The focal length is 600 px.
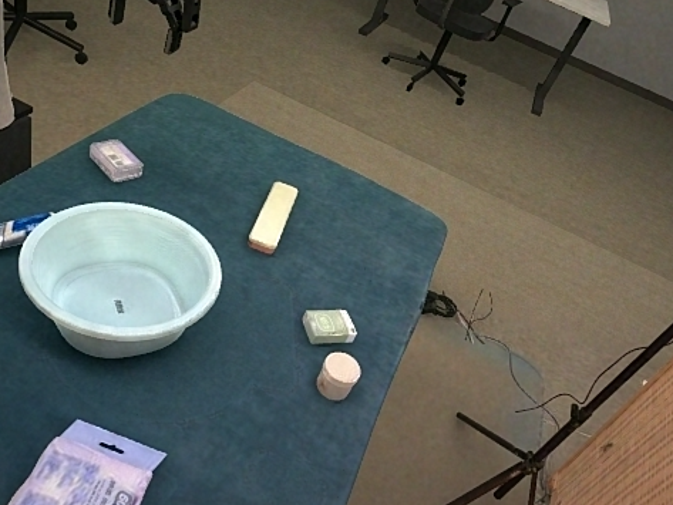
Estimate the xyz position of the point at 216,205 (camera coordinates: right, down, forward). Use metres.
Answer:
(-0.220, -0.086, 1.090)

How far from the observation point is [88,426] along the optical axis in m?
0.658

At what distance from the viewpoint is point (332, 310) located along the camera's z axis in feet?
3.116

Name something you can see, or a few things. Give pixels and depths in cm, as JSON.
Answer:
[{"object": "light blue basin", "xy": [87, 273], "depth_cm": 86.2}]

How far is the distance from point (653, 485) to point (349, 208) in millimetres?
889

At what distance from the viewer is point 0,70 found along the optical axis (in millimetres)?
999

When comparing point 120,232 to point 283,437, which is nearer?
point 283,437

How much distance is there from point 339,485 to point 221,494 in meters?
0.151

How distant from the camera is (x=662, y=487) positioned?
1.286 meters

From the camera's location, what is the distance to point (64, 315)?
687mm

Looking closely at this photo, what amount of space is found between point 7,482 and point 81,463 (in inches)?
4.04

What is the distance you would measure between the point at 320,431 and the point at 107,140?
69.9cm

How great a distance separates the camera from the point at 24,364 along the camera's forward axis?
72.4cm

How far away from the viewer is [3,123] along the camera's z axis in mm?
1042

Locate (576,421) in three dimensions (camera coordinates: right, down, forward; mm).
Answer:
(570, 404, 1452)

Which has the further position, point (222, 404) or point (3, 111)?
point (3, 111)

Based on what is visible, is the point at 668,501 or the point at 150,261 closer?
the point at 150,261

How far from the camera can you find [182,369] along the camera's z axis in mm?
799
